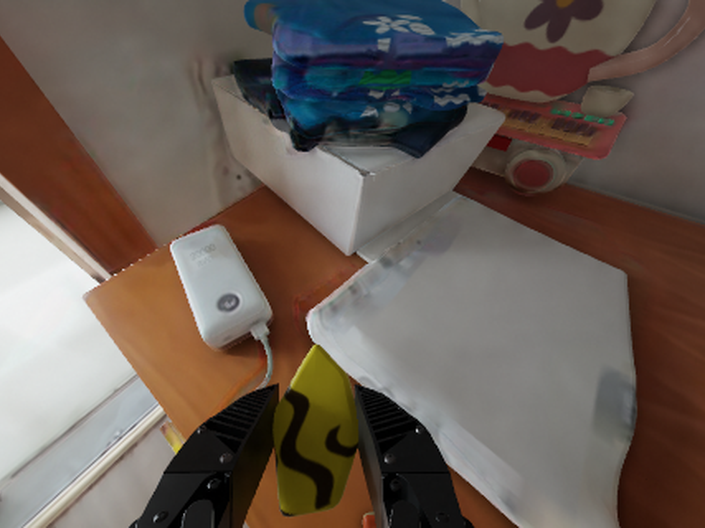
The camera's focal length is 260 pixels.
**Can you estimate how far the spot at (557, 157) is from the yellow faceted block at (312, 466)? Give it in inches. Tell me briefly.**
Straight line: 17.9 inches.

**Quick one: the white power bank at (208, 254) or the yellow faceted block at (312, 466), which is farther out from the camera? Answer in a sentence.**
It would be the white power bank.

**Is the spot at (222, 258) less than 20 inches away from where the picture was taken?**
Yes

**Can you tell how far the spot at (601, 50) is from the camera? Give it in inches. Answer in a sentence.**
Its depth is about 13.6 inches.

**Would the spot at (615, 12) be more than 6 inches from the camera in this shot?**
Yes

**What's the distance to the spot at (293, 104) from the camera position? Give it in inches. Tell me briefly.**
Around 9.6 inches.

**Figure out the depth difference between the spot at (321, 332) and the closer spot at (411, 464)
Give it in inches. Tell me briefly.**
Approximately 5.8 inches.

